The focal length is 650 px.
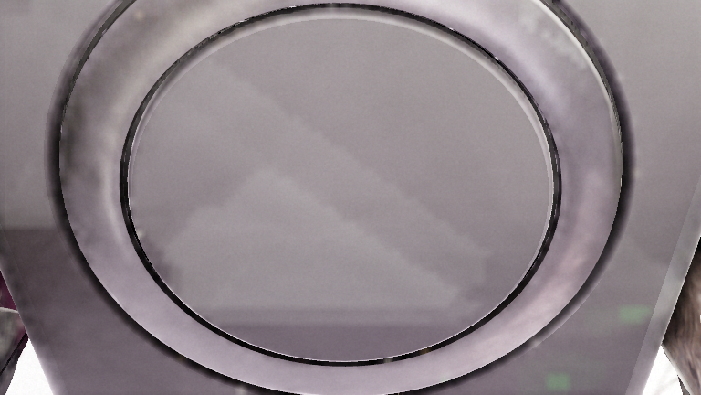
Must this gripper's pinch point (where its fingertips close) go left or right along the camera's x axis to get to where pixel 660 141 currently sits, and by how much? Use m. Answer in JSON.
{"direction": "right", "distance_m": 0.029}

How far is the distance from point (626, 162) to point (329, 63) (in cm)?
3.0

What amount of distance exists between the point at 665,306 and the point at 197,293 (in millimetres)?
51

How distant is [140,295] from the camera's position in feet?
0.232

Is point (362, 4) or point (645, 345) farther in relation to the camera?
point (645, 345)

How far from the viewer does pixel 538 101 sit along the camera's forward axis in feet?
0.188

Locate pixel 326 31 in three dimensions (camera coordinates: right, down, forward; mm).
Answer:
(-2, -14, 54)

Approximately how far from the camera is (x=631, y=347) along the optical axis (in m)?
0.075

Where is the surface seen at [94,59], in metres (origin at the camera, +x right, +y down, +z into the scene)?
(-0.022, -0.012, 0.055)

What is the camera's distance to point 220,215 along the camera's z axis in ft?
0.211

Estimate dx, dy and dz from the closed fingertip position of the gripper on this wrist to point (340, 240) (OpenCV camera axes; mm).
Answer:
(0, -2, -14)

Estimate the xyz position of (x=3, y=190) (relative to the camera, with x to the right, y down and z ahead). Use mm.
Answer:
(-34, -1, 63)

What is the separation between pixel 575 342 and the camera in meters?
0.074

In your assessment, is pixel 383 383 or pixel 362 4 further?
pixel 383 383

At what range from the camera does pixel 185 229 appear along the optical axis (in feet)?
0.215

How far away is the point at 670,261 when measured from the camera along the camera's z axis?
0.067 meters

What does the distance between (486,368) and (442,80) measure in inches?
1.51

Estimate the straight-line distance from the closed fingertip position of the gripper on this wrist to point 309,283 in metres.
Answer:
0.011

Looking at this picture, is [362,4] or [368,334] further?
[368,334]

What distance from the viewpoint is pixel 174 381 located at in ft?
0.258

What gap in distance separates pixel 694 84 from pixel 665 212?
1.4 cm

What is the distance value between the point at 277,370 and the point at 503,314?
0.090 feet

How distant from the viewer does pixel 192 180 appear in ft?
0.204
